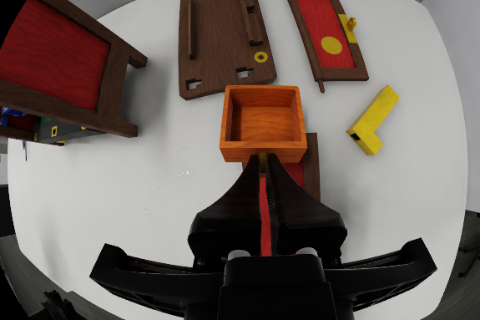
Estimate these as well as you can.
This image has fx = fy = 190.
- Distance, please: fingertips to the door at (x=320, y=26).
A) 34.6 centimeters
B) 18.8 centimeters
C) 10.2 centimeters
- B
- If I wanted my jaws lined up with the board at (x=235, y=17), how far would I slide sideways?
A) left: 2.9 centimeters
B) right: 2.9 centimeters
- A
- Would a 7.6 centimeters advance of the TCP along its approach vector fall short of the board at (x=235, y=17)?
A) Yes
B) No
- A
